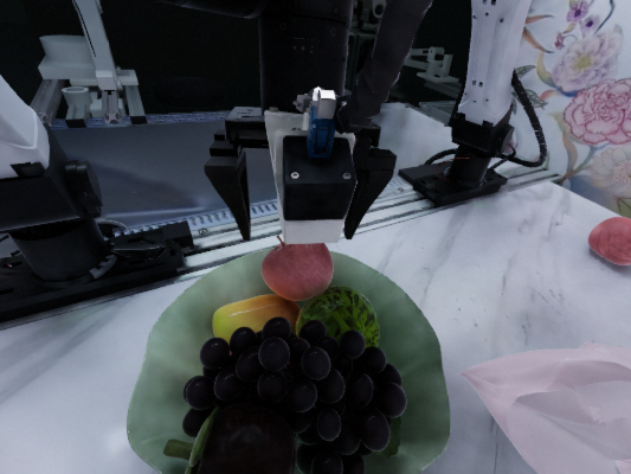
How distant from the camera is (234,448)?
5.77 inches

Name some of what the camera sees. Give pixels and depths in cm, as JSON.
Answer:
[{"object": "round red fruit", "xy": [296, 275], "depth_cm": 24.7}]

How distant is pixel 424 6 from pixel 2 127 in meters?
0.248

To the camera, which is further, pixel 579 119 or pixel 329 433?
pixel 579 119

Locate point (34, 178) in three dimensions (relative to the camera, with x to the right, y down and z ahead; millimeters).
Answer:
(-195, -41, 218)

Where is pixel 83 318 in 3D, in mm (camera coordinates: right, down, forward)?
(-227, 80, 304)

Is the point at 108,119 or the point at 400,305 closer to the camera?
the point at 400,305

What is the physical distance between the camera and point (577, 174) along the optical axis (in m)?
0.657

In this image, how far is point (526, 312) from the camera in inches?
13.83

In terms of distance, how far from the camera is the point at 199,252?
15.72 inches

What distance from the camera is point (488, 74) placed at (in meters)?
0.386

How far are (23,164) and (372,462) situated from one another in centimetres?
30.7

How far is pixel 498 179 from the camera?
57.9 cm

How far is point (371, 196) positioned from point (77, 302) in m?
0.323

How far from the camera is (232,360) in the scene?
208mm

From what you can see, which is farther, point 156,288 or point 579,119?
point 579,119

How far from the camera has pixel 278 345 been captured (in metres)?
0.171

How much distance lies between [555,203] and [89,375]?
76.2 centimetres
